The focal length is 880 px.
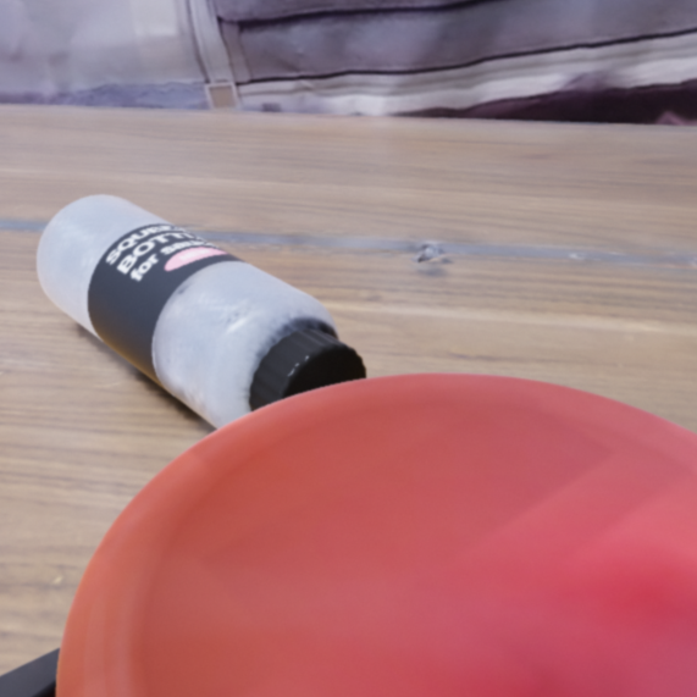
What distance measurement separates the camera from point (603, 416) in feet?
0.357

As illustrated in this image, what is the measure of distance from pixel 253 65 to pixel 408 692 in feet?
2.404

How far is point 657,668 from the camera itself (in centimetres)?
7.8

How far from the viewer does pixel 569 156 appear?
2.110ft

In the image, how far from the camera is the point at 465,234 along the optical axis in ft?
1.712

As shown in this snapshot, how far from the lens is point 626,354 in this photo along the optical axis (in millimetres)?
397

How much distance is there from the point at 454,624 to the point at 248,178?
56.2cm

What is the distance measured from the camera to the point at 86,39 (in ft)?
2.544

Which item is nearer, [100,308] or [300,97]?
[100,308]

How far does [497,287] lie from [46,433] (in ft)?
0.773

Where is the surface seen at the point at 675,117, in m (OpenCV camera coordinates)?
(0.269, -0.190, 0.719)

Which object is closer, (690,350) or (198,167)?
(690,350)

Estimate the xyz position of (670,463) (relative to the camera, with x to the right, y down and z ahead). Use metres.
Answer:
(0.038, 0.014, 0.103)

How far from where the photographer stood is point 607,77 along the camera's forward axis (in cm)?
70.9

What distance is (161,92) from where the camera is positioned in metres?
0.784

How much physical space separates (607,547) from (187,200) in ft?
1.722

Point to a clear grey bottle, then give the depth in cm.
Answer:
[211, 344], 31.2 cm

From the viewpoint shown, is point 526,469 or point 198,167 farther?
point 198,167
